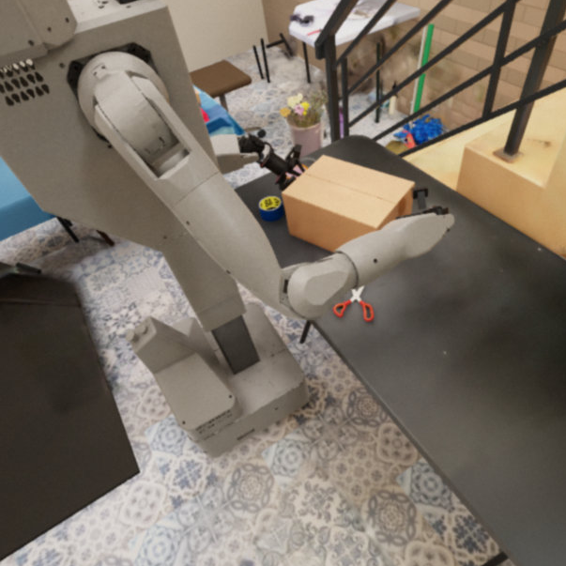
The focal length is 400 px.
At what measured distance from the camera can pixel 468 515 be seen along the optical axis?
4.476 feet

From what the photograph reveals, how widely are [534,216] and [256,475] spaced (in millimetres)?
1376

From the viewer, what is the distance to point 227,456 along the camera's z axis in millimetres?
1658

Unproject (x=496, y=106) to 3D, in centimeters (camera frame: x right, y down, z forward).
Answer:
(132.7, -109.2, 247.4)

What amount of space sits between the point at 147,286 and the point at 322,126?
1530mm

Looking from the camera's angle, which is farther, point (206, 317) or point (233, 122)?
point (233, 122)

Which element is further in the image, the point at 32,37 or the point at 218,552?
the point at 218,552

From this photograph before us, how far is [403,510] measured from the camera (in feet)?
4.64

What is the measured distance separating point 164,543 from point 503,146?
6.026ft

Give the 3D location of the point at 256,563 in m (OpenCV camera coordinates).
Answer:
(-0.093, 1.005, 1.386)

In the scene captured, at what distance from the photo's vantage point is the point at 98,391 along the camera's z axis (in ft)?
6.40

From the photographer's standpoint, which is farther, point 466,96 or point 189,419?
point 466,96

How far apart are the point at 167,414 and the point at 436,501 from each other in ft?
3.92

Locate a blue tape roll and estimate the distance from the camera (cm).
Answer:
[273,216], 147.6 cm

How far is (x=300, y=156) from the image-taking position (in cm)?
286.2

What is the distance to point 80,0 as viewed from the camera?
817mm

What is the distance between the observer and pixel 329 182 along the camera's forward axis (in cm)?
129.8

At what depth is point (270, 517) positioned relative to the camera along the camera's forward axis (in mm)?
1476
